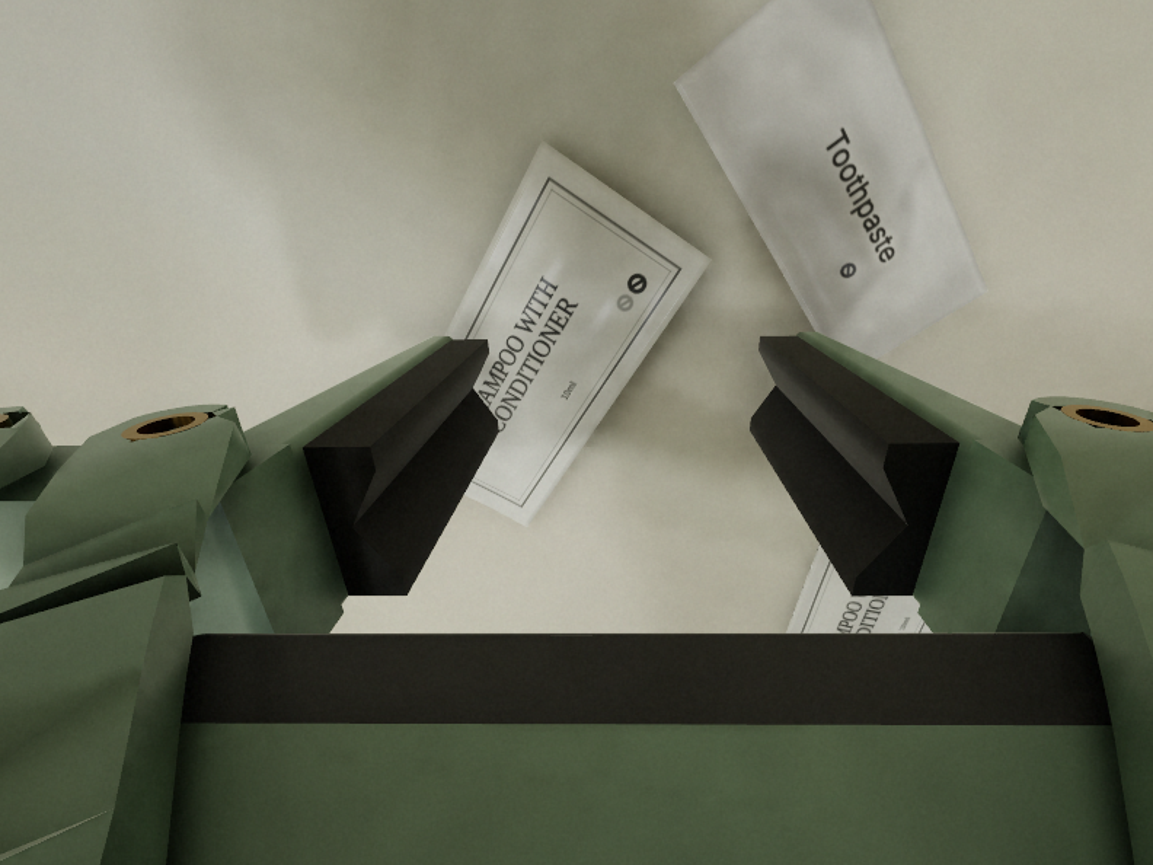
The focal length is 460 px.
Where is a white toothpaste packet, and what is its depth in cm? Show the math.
Pixel: (830, 211)
Endpoints: (759, 8), (937, 321)
Span in pixels = sqrt((937 - 759)^2 + (321 - 8)^2) = 360 px
Real span: about 8.3 cm
Depth = focal length * real span / span in pixels = 460 * 8.3 / 360 = 10.6 cm
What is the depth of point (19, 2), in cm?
9.6
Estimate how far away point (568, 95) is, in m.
0.101
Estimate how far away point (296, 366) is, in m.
0.127
